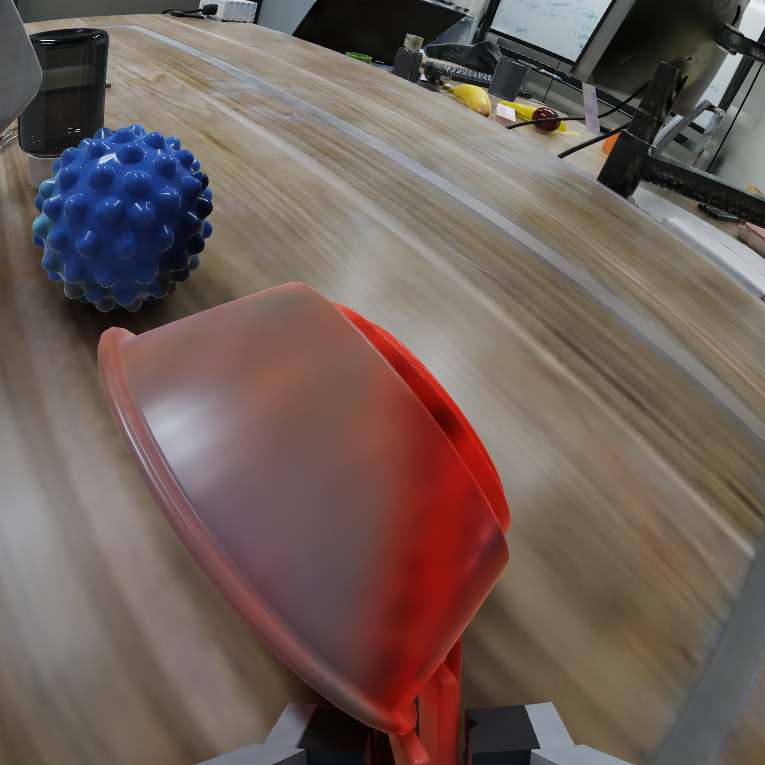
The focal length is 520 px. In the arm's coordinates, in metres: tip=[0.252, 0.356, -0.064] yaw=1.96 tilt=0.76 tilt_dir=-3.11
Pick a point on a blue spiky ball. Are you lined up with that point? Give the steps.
Blue spiky ball: pixel (114, 217)
Where the gripper would land if it went straight down: (390, 751)
Error right in the image ~ -0.096 m
Error up in the image ~ 0.105 m
Image right, in the arm's axes = (cos(yaw), sin(yaw)) = (cos(1.96), sin(1.96)) = (-0.379, 0.925)
Image up, in the arm's axes = (-sin(yaw), cos(yaw)) = (-0.925, -0.379)
Move = error right * image right + error up * image up = -0.096 * (-0.379, 0.925) + 0.105 * (-0.925, -0.379) = (-0.061, -0.129) m
Target = tip + move = (0.252, 0.356) + (-0.061, -0.129) = (0.191, 0.227) m
Length of the move = sqrt((-0.061)**2 + (-0.129)**2) = 0.143 m
Lined up (within 0.02 m)? 0.143 >= 0.02, so no
